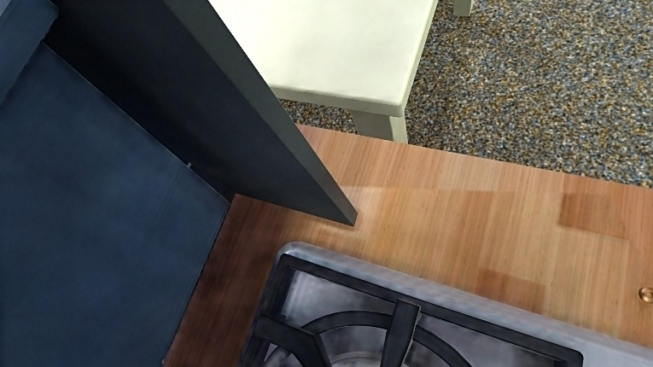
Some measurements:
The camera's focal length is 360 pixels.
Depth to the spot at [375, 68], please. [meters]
0.280 meters
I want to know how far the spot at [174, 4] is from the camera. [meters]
0.064 meters
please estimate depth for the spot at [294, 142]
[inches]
4.6 inches
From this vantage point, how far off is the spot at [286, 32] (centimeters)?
31.8 centimeters
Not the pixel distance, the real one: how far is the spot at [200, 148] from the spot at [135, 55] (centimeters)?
6.7 centimeters
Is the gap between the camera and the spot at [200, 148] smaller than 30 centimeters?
yes
